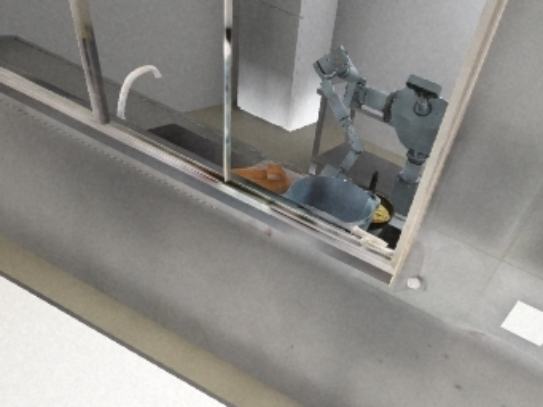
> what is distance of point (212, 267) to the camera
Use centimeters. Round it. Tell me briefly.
It's roughly 169 centimetres from the lens.
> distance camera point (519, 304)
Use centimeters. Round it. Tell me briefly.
The camera is 85 centimetres from point (519, 304).
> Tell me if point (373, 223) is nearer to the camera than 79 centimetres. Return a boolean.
false
